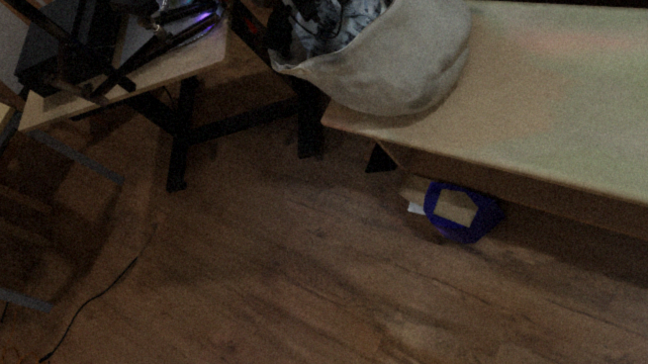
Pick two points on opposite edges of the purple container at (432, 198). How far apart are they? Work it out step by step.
Physical size ≈ 16.1 cm
Opposite edges: (440, 232), (457, 186)
Size in pixels = √((457 - 440)² + (232 - 186)²) = 49 px
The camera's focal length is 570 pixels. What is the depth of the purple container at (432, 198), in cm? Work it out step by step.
Depth = focal length · physical size / size in pixels = 570 · 16.1 / 49 = 187.3 cm
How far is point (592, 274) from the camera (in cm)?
159.1
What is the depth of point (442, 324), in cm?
174.8
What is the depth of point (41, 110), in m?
2.198
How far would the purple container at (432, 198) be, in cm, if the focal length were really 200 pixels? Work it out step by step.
Depth = focal length · physical size / size in pixels = 200 · 16.1 / 49 = 65.7 cm
